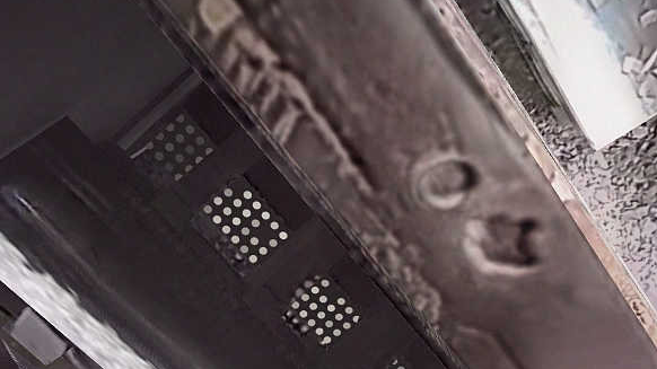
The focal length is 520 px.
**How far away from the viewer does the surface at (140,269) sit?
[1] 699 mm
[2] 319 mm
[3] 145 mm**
2

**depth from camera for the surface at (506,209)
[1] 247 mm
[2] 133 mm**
2

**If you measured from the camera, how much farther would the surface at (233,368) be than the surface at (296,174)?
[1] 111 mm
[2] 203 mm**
2

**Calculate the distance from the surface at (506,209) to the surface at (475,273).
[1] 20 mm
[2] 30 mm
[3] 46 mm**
1

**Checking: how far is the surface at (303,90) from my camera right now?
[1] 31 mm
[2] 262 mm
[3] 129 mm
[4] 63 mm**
3

